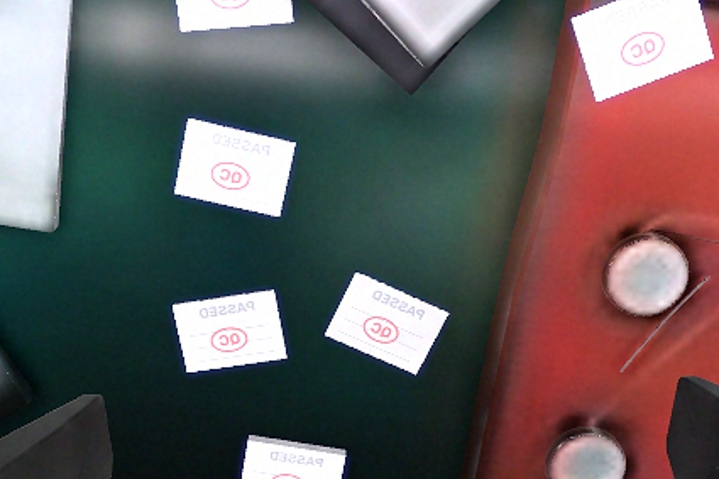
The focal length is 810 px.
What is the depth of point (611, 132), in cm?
31.6
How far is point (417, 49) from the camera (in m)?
0.30
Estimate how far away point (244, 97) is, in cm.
34.1
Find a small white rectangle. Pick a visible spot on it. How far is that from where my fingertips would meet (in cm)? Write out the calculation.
Where the fingertips would meet: at (389, 418), depth ≈ 12.9 cm
Small white rectangle: at (405, 334), depth ≈ 36.8 cm
Forward = object depth - fingertip depth = 36.8 - 12.9 = 23.9 cm
Right of the fingertips ≈ 1.7 cm
Down from the fingertips ≈ 1.7 cm
Distance = sqrt(forward^2 + right^2 + down^2) = sqrt(23.9^2 + 1.7^2 + 1.7^2) = 24.0 cm
